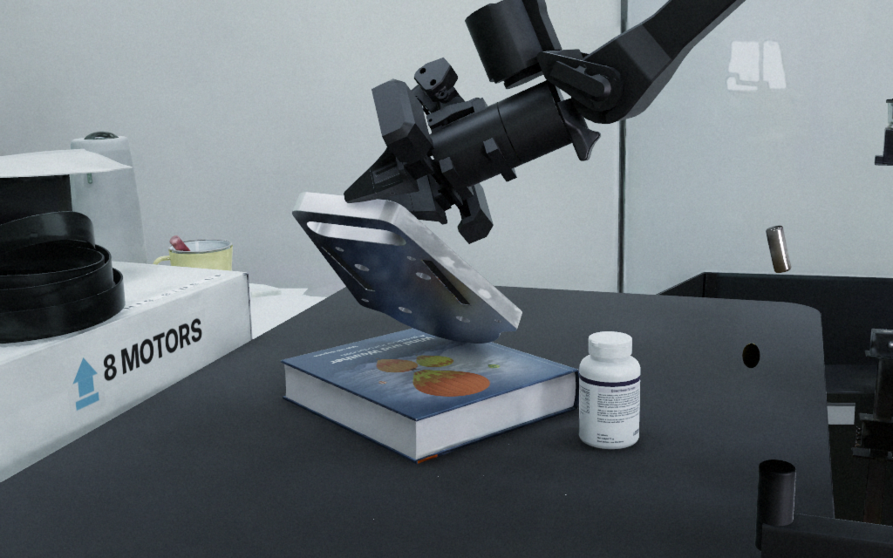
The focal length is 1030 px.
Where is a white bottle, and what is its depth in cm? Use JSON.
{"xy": [604, 422], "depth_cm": 94.2}
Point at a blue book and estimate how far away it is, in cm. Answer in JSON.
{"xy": [424, 391], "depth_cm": 98.5}
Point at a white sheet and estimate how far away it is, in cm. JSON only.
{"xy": [81, 161], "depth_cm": 129.9}
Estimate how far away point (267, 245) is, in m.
2.388
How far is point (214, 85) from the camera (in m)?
2.318
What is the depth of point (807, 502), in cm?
83.5
